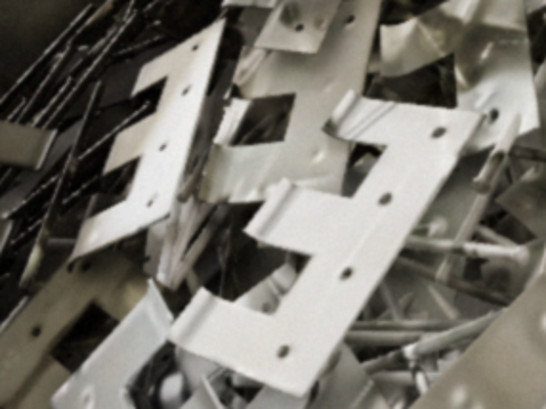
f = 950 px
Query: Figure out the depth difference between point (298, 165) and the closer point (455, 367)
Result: Estimated 9.3 centimeters.
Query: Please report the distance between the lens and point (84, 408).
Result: I'd estimate 28.6 centimeters.
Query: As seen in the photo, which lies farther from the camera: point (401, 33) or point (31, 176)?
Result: Point (31, 176), it's more distant.
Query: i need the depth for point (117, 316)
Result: Around 31.0 centimeters.
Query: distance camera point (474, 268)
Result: 28.7 centimeters, roughly.
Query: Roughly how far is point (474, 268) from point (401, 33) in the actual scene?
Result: The distance is about 8.3 centimeters.
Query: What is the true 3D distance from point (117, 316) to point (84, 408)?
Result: I get 3.4 centimeters.
